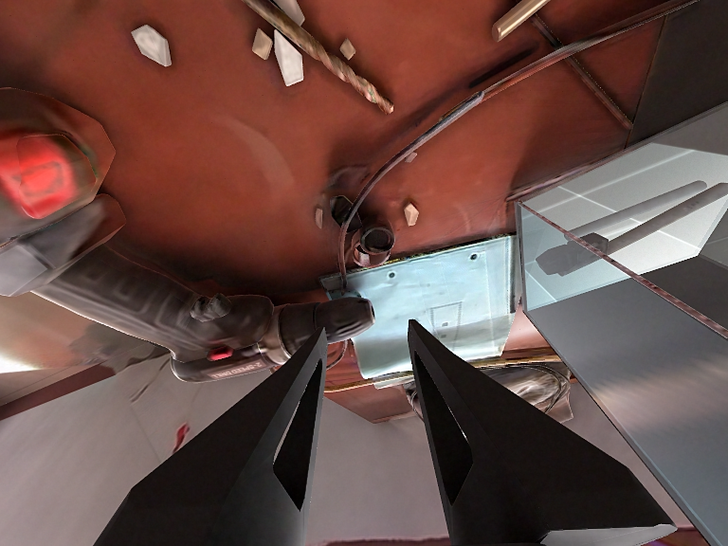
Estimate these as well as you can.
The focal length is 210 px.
How far does the cordless drill at (132, 297) lie from the point of view of this shot? Round it.
=> about 5 inches
How much distance separates the camera from the small dark cylinder at (372, 240)? Round it.
=> about 6 inches
How far off is the cord at (533, 68) from whoever took this picture? Round it.
=> about 4 inches
What's the camera's distance to the white chip at (291, 68)? Round it.
=> about 4 inches
which is deeper pixel (317, 383) or pixel (82, 227)
=> pixel (82, 227)
